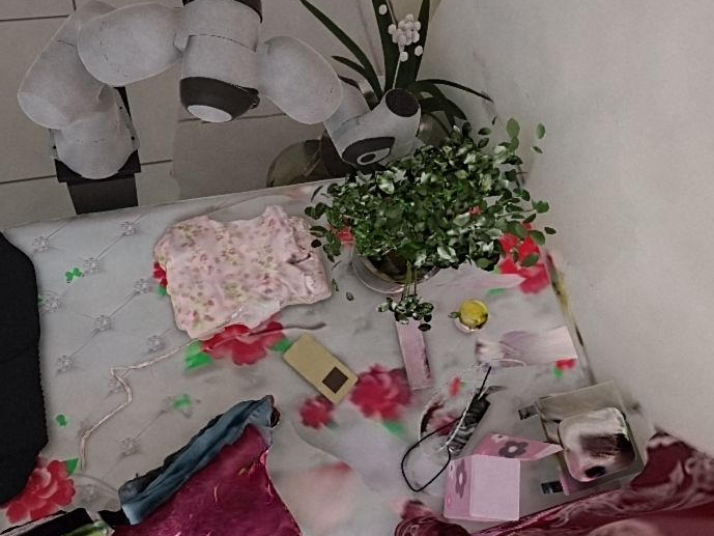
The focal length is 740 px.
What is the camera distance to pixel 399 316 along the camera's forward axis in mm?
1476

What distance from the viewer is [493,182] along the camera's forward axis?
142.2cm

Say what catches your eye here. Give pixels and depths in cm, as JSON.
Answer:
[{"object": "long leaved potted plant", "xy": [411, 47], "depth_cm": 184.4}, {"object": "pink floral cloth", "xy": [230, 290], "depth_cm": 155.1}, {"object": "leafy plant", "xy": [419, 237], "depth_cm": 139.4}]

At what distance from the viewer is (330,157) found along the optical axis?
2.212 m

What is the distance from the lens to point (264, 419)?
1.333 meters

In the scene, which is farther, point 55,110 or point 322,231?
point 322,231

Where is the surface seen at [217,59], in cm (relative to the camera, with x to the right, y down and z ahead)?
(-20.6, -30.7, 109.6)

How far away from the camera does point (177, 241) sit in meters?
1.561

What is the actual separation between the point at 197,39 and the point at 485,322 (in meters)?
0.896

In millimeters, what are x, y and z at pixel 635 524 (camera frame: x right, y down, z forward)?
(472, 433, 1241)

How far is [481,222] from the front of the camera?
1.403 metres

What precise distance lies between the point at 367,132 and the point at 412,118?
9.2 cm

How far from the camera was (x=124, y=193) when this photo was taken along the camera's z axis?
1.711 meters

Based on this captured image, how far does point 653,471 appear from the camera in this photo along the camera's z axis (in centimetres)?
146.9

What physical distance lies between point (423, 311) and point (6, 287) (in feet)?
2.718

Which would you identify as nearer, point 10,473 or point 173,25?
point 173,25

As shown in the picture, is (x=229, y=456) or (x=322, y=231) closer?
(x=229, y=456)

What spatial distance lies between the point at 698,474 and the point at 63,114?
1.313 meters
